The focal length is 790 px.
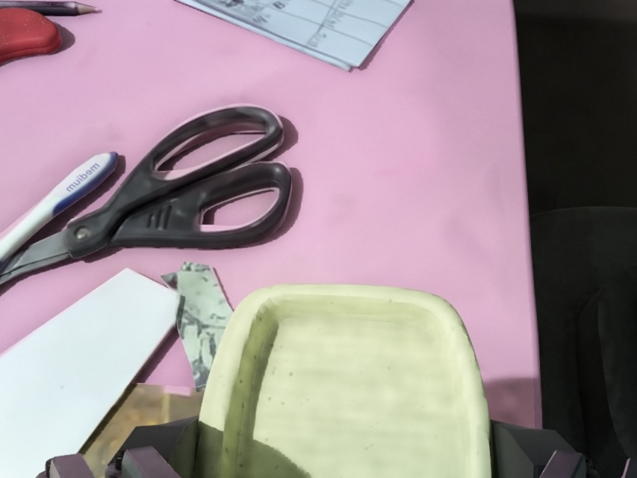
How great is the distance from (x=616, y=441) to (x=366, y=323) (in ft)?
1.830

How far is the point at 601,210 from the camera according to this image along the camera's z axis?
95.3cm

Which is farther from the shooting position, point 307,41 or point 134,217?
point 307,41

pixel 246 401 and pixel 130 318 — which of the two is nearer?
pixel 246 401

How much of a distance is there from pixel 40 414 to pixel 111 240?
87mm

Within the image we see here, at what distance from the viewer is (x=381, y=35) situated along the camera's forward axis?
457mm

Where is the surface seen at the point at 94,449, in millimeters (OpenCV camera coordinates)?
(-91, 85, 319)

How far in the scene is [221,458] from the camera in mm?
206

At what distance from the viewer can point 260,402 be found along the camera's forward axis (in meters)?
0.223

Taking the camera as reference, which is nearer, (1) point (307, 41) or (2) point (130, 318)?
(2) point (130, 318)

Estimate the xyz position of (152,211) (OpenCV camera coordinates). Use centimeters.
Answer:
(-8.0, -1.3, 37.7)

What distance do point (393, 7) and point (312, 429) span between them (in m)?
0.322

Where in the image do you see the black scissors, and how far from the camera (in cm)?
[163, 213], 37.7 cm

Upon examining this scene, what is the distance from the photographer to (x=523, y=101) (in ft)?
4.590

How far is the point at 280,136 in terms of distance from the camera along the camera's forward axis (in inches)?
15.91

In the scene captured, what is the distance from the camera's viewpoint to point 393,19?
1.529 ft

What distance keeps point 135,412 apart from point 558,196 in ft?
3.514

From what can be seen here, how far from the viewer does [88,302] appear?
35.2cm
